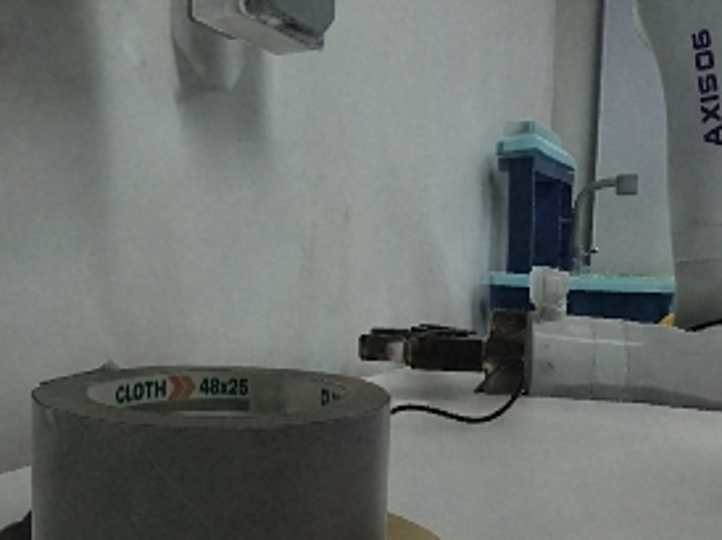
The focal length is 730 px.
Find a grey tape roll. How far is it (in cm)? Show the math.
Position in the image: (117, 525)
Endpoints: (31, 491), (387, 504)
Span in the image = sqrt((387 - 31)^2 + (504 - 491)^2) = 356 px
Physical span: about 9.1 cm
Distance from the camera = focal length * physical span / span in the image = 730 * 9.1 / 356 = 18.7 cm
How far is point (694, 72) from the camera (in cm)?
58.5
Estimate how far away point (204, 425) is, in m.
0.17
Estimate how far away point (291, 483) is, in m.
0.17
